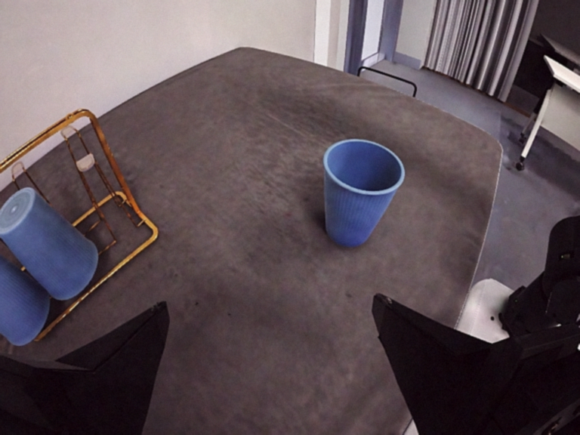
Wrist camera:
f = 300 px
the spot at pixel (404, 249) or the blue cup seen at (51, 248) nearer camera: the blue cup seen at (51, 248)
straight-line distance the spot at pixel (53, 353) to the gold cup holder seen at (82, 166): 9 inches
the gold cup holder seen at (82, 166) camera range: 9 inches
